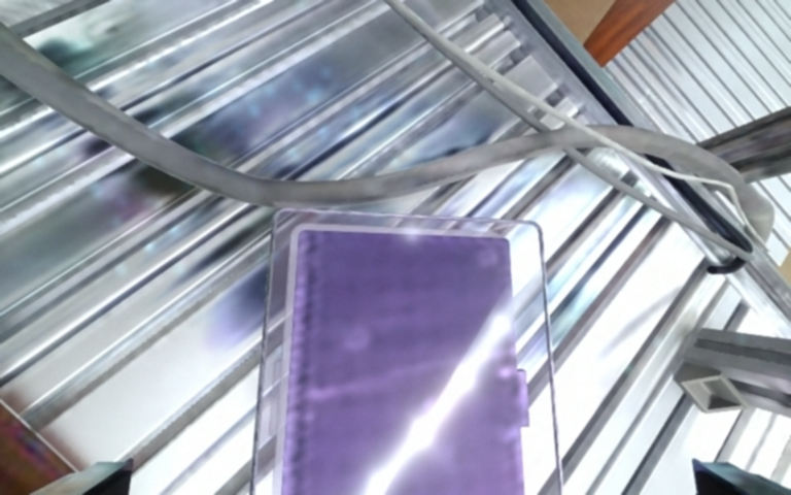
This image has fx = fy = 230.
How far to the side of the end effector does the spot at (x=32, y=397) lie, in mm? It's 156 mm left.
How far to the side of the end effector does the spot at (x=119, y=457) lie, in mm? It's 121 mm left.
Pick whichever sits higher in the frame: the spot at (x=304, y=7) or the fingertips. The spot at (x=304, y=7) is higher in the frame.
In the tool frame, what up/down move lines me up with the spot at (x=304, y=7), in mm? Move the gripper 206 mm up.
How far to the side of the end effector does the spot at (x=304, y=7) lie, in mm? It's 59 mm left.
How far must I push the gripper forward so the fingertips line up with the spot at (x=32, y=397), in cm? 4.4 cm.
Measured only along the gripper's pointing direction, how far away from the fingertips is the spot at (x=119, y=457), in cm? About 5.0 cm along the axis.
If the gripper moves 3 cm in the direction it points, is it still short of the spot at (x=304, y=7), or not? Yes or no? Yes
